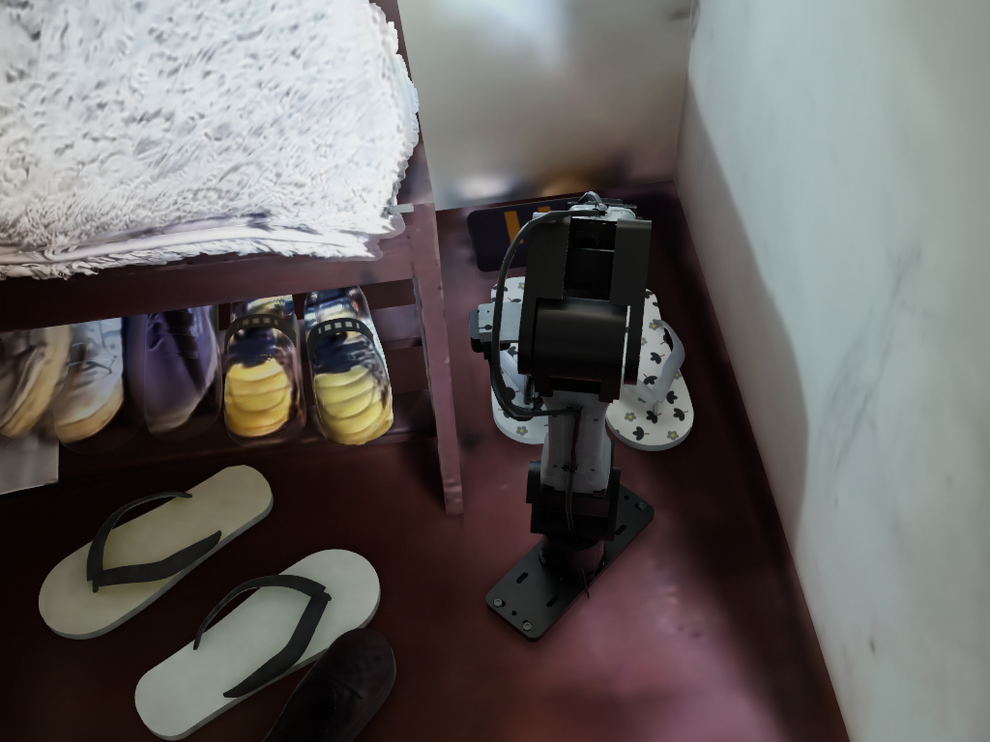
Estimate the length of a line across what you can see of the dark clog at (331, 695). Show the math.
Actual span ≈ 7.4 cm
Edge pixels: (305, 675), (366, 723)
Span in the image = √((366 − 305)² + (723 − 675)²) = 78 px
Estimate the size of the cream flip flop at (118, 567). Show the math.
Actual span ≈ 25.8 cm
Edge pixels: (46, 623), (251, 467)
Span in the image = √((251 − 46)² + (623 − 467)²) = 258 px
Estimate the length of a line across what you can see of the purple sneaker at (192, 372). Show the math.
Actual span ≈ 7.7 cm
Edge pixels: (144, 372), (221, 372)
Span in the image = 221 − 144 = 77 px
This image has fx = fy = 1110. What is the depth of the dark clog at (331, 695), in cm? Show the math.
Distance = focal length × actual span ÷ span in the image = 1110 × 7.4 ÷ 78 = 105.3 cm
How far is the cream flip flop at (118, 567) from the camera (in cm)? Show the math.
Distance = focal length × actual span ÷ span in the image = 1110 × 25.8 ÷ 258 = 111.0 cm
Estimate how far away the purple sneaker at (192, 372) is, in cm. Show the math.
Distance = focal length × actual span ÷ span in the image = 1110 × 7.7 ÷ 77 = 111.0 cm
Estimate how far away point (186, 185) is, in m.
0.830
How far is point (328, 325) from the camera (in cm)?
110.8
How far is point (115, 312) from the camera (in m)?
0.887
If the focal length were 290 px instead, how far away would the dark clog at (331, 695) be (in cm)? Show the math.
Distance = focal length × actual span ÷ span in the image = 290 × 7.4 ÷ 78 = 27.5 cm
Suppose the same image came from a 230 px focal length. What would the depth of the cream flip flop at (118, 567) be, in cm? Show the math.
Distance = focal length × actual span ÷ span in the image = 230 × 25.8 ÷ 258 = 23.0 cm
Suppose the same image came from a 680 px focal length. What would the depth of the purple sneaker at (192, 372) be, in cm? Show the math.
Distance = focal length × actual span ÷ span in the image = 680 × 7.7 ÷ 77 = 68.0 cm
